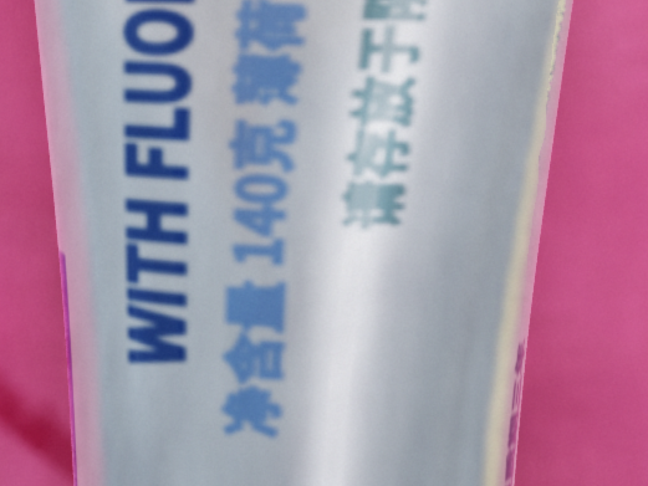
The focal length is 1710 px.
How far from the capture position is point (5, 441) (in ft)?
0.646

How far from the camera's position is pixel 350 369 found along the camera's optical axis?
137mm

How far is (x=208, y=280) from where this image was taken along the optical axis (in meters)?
0.139

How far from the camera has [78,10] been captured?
146 millimetres

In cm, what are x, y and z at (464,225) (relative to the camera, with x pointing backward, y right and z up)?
(-13.8, 1.1, 0.1)

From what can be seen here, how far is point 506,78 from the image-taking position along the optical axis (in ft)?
0.452

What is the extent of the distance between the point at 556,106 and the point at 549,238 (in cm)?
5.1

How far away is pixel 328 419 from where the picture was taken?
0.451 feet

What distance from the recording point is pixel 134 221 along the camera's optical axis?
142 mm

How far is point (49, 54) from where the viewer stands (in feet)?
0.491

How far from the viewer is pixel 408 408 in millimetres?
138

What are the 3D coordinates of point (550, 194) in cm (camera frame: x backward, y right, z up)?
(-19.2, 2.5, 0.5)

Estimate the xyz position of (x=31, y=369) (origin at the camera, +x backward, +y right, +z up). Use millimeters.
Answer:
(-195, -34, -15)

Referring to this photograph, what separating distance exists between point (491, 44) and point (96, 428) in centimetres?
4.7
